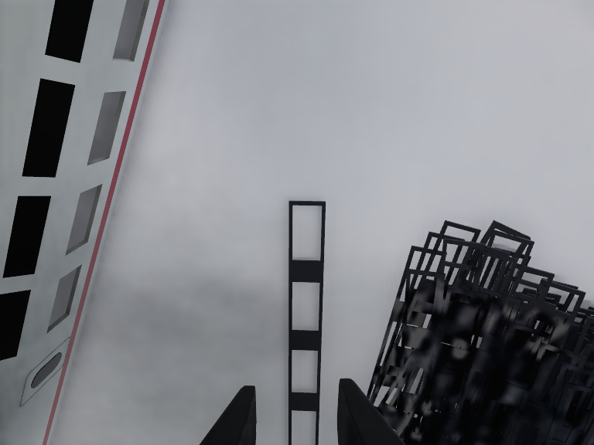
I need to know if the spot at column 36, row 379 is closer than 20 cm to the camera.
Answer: yes
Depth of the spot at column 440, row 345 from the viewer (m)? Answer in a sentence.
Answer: The spot at column 440, row 345 has a depth from the camera of 0.119 m.
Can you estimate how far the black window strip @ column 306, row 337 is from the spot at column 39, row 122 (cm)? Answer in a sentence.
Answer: The distance of the spot at column 39, row 122 from the black window strip @ column 306, row 337 is about 8.6 cm.
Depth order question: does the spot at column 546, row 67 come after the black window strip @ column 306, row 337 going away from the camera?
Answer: no
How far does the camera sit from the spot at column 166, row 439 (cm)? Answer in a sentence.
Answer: Along the camera's viewing axis, the spot at column 166, row 439 is 14.6 cm out.
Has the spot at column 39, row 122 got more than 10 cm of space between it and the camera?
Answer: no
